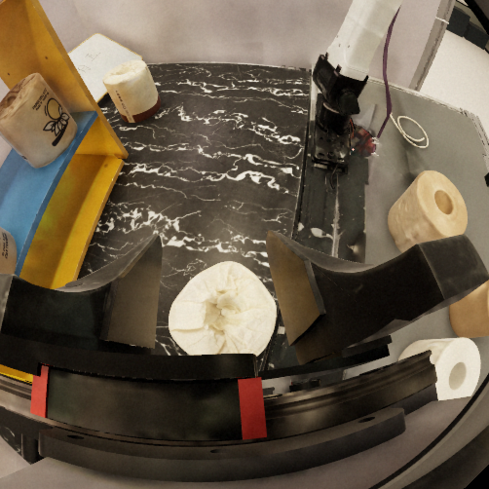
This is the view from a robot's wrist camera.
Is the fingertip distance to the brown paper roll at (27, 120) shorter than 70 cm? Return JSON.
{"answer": true}
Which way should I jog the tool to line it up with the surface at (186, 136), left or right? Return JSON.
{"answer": "left"}
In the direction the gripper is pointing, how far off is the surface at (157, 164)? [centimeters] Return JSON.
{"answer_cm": 31.2}
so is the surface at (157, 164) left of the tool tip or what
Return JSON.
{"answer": true}
